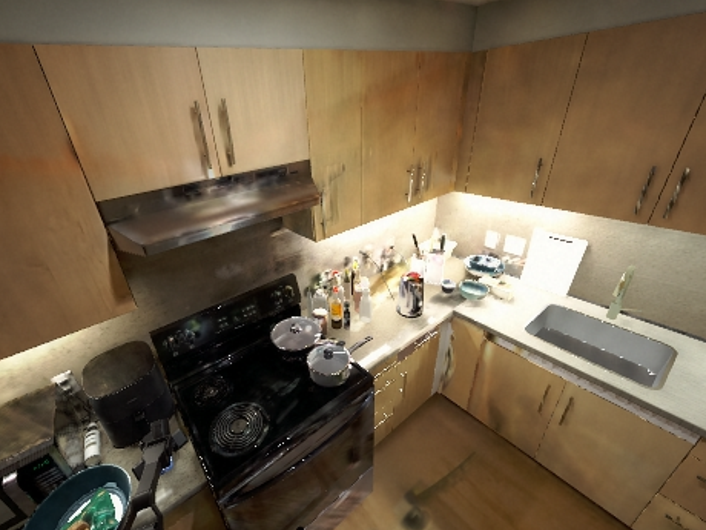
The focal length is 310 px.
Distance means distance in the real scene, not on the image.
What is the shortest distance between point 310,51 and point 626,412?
1.998 metres

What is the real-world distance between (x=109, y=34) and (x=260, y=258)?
41.94 inches

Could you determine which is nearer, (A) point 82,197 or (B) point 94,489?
(A) point 82,197

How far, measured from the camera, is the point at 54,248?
2.505 feet

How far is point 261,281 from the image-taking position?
1.666 m

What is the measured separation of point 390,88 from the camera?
146.3 cm

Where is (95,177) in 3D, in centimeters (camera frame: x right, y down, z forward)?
(-73.9, -24.9, 78.2)

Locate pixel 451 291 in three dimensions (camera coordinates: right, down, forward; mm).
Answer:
(607, 171, 2136)

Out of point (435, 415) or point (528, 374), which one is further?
point (435, 415)

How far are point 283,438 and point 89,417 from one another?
0.899 metres

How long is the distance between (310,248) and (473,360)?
1220 millimetres

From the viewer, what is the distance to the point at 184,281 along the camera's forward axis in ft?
4.448

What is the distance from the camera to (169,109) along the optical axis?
86.1 centimetres

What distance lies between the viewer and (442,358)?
2243mm

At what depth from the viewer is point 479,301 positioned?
2082 mm

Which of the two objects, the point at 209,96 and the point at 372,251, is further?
the point at 372,251

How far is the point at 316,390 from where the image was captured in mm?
1361
